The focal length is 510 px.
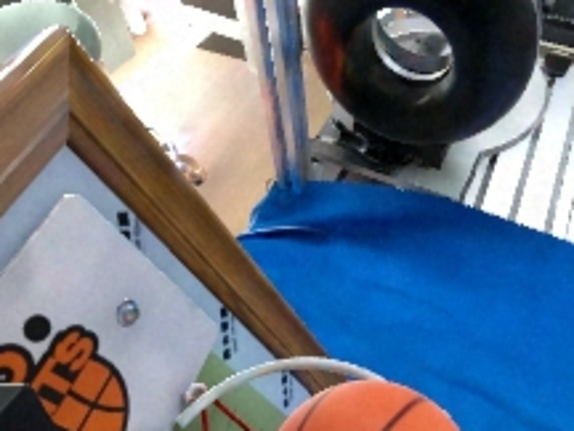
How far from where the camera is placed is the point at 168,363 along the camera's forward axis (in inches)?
9.51

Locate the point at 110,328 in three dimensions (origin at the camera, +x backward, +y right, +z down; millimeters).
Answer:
(-217, -69, 46)

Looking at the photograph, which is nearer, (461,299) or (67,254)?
(67,254)

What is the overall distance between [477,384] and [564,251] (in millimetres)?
175

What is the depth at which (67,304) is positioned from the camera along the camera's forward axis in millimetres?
202

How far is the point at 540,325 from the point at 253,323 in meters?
0.30

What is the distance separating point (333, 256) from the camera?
1.733ft

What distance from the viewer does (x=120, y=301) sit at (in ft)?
0.73

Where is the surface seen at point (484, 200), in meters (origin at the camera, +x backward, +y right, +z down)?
(-0.553, 0.228, -0.017)

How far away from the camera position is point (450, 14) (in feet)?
1.44

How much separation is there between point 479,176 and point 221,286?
1.315 ft

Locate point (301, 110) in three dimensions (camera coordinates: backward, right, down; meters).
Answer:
(-0.498, 0.018, -0.099)

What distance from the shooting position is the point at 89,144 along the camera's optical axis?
0.727 feet

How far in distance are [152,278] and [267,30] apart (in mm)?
271

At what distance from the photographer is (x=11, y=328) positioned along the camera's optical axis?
0.609 ft

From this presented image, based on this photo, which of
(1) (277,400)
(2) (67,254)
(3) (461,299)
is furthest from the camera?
(3) (461,299)

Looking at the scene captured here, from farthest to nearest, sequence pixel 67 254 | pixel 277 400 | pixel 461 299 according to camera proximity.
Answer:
pixel 461 299, pixel 277 400, pixel 67 254

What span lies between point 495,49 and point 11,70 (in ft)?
1.27

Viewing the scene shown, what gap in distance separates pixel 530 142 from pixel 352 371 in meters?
0.50

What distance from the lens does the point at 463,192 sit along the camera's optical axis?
55.3 centimetres

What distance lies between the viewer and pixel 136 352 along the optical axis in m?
0.23

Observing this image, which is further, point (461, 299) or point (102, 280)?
point (461, 299)
